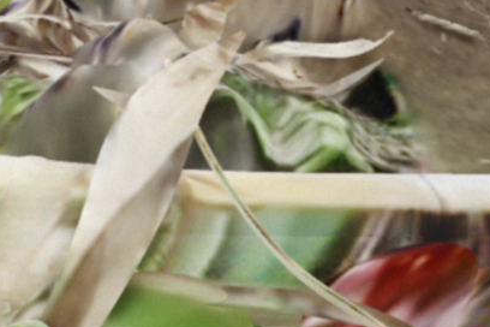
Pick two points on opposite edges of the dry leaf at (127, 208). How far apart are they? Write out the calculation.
Real span ≈ 2.5 cm
Edge pixels: (89, 191), (159, 223)
Span in the image = √((159 − 89)² + (223 − 191)²) = 77 px
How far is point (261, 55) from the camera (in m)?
0.36
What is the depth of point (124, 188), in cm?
20.6
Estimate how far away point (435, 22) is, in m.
0.45
